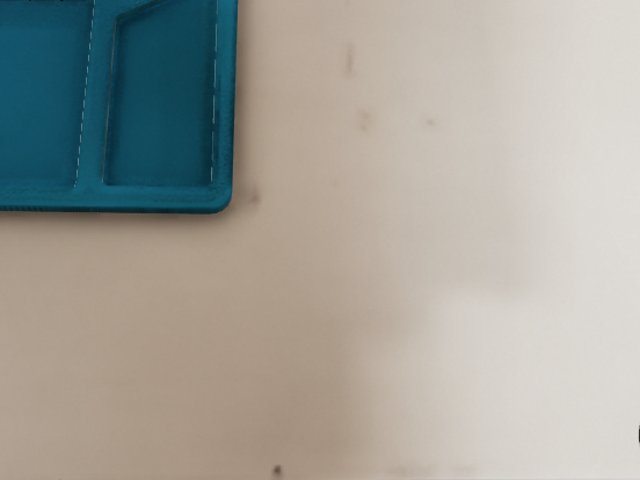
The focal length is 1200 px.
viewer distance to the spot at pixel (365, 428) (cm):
25.8
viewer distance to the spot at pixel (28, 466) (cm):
25.0
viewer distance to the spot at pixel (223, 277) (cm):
27.2
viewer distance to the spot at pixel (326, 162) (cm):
28.7
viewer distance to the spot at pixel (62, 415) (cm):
25.5
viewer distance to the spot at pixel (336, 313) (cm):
26.9
